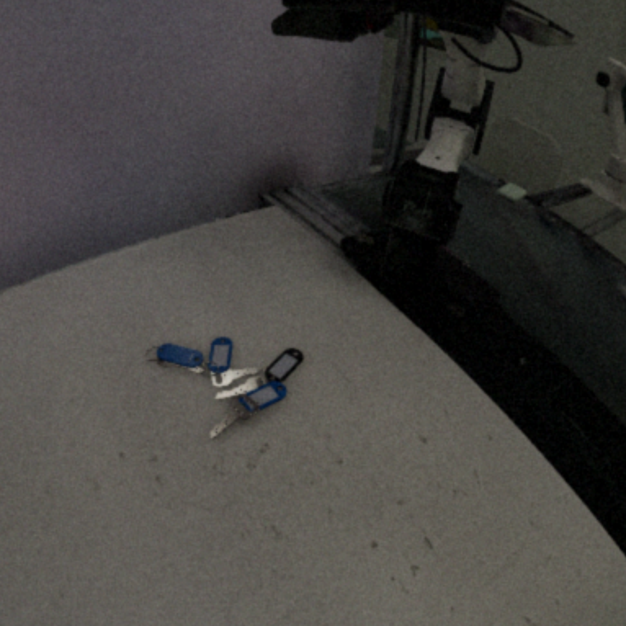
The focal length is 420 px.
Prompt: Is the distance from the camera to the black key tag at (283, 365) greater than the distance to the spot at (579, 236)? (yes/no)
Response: no

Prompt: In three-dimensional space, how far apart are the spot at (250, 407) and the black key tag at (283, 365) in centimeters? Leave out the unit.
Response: 6

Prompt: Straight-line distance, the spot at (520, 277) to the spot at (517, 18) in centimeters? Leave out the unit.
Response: 41

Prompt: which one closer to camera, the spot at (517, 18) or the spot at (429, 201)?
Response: spot at (429, 201)

